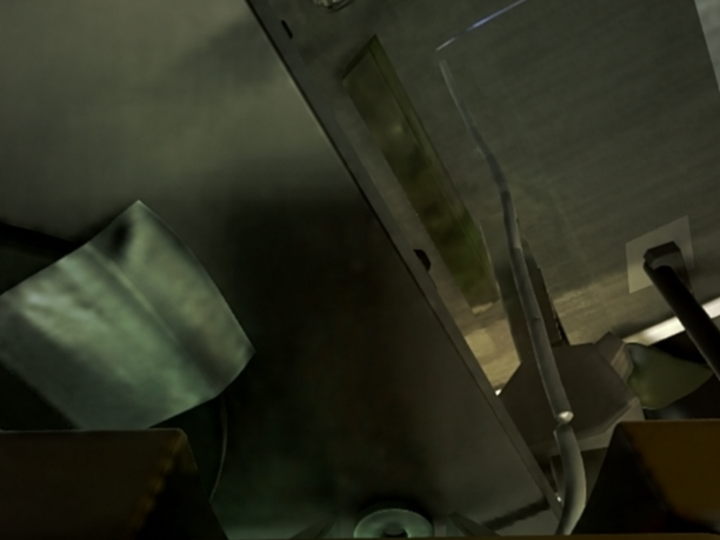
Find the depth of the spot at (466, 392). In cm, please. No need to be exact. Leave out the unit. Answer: 14
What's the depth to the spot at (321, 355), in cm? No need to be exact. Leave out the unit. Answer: 13
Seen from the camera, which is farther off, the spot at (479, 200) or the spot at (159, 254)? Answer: spot at (479, 200)
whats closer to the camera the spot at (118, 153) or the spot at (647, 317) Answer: spot at (118, 153)
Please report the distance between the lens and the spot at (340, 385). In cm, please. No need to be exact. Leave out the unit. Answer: 14
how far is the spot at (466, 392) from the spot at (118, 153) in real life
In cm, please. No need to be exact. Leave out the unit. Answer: 8
